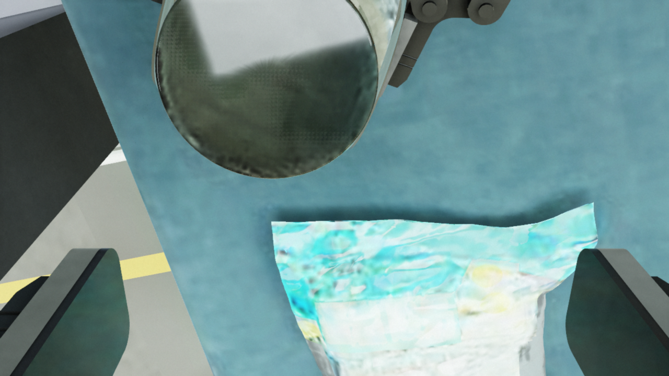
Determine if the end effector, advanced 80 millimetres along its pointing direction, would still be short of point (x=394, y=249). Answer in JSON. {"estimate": true}
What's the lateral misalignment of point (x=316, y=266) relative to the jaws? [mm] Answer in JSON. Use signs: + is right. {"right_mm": -12}
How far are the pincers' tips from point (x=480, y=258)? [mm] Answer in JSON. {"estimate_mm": 217}
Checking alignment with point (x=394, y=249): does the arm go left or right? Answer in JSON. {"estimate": "right"}
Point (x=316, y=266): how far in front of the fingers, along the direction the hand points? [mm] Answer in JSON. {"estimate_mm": 177}
